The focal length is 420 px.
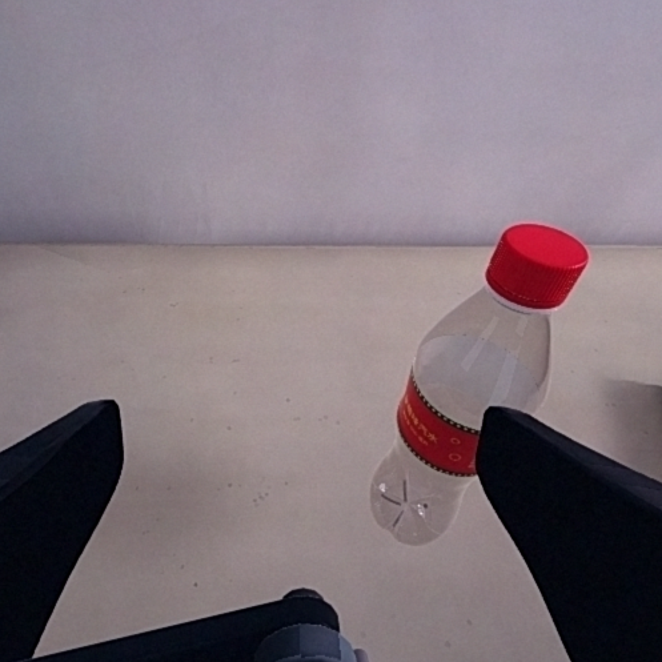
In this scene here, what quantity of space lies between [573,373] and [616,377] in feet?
0.14

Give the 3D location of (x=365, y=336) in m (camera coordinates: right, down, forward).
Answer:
(0.034, 0.005, 0.447)

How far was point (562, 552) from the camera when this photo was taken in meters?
0.09

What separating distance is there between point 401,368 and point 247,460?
0.17 metres

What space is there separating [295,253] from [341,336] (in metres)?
0.15

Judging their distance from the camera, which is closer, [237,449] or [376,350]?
[237,449]

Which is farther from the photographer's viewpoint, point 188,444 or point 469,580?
point 188,444

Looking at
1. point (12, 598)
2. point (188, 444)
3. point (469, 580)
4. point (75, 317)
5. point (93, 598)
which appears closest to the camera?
point (12, 598)

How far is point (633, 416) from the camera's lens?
41.0 centimetres

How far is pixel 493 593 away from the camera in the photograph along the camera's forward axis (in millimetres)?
292

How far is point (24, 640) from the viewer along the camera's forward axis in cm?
7.4

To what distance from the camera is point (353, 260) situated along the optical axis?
0.54 meters

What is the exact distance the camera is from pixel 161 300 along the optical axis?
45.4 centimetres

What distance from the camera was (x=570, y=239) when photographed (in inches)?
6.39

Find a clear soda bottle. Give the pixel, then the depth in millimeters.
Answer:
(413, 496), 259 millimeters

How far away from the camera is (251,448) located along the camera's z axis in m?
0.34

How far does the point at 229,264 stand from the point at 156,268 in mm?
88

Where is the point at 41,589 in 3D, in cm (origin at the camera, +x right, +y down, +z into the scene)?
(-5.6, 4.9, 7.8)
